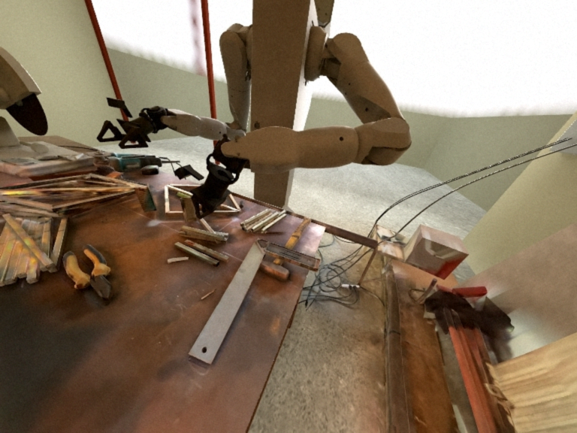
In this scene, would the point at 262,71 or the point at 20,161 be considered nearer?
the point at 262,71

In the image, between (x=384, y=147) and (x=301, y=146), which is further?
(x=384, y=147)

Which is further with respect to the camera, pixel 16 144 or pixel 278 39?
pixel 16 144

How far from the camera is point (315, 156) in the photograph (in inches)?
16.36

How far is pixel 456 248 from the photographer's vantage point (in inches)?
35.78

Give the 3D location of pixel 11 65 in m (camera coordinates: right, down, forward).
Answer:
(-1.092, -0.597, 0.669)

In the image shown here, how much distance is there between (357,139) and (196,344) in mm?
553

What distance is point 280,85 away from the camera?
2.036 feet

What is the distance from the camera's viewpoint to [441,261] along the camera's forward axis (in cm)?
95.5

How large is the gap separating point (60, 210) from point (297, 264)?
711mm

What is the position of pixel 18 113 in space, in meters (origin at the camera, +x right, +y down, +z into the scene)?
(-1.301, -0.494, 0.817)

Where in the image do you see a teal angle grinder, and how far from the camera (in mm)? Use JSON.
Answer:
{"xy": [152, 161], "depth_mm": 944}

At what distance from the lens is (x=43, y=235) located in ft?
1.485

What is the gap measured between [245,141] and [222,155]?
61 mm

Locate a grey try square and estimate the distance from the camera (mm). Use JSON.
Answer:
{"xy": [255, 257], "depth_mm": 469}

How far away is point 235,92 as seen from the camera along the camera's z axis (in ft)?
2.693

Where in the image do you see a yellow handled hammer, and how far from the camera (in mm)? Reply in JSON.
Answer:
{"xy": [268, 268], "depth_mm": 451}

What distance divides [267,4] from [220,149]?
535mm

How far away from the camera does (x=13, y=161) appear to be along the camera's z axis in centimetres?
71.0

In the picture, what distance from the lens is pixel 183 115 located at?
0.731m

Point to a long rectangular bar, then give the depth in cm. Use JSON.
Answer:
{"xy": [34, 270], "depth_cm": 37.1}
